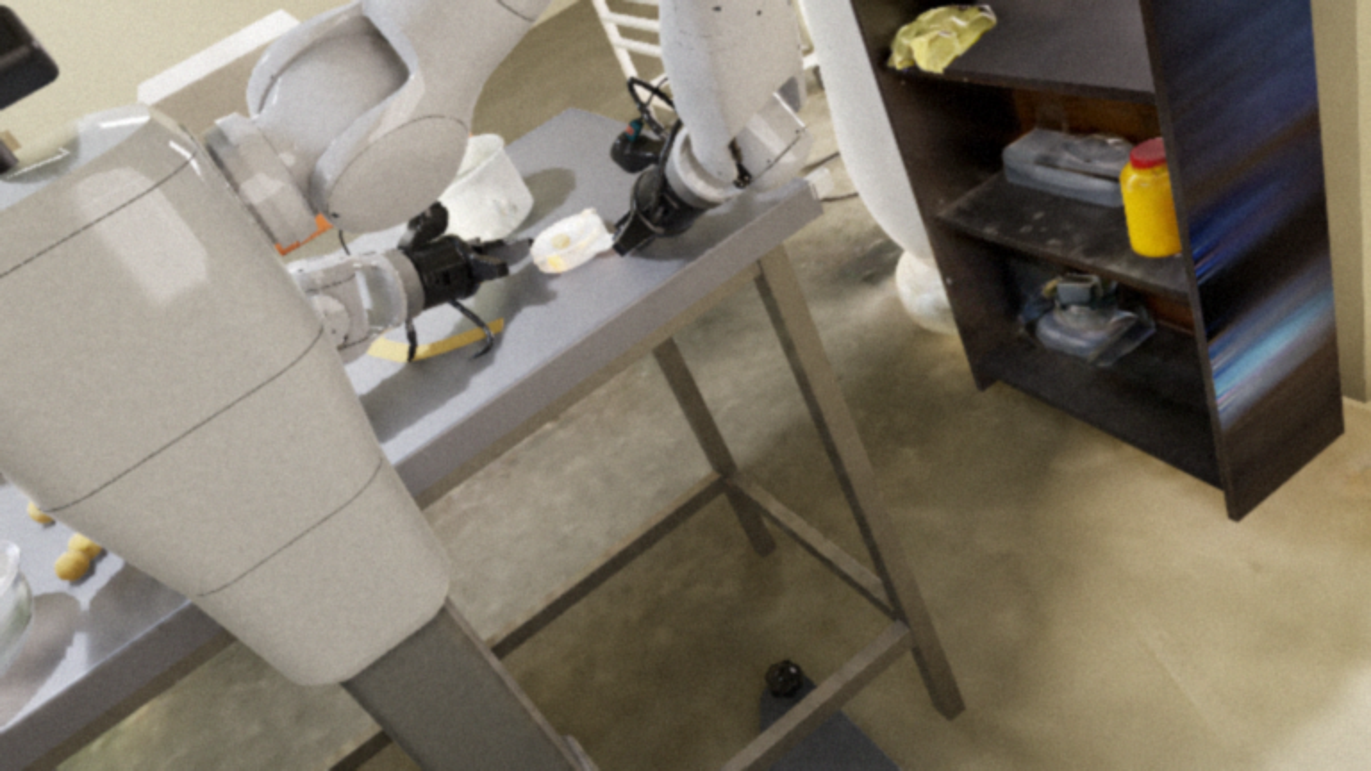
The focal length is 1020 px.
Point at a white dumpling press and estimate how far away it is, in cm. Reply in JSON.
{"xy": [581, 236], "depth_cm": 118.6}
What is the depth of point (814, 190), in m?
1.09
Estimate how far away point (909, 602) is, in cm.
146.2
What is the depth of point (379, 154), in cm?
67.3
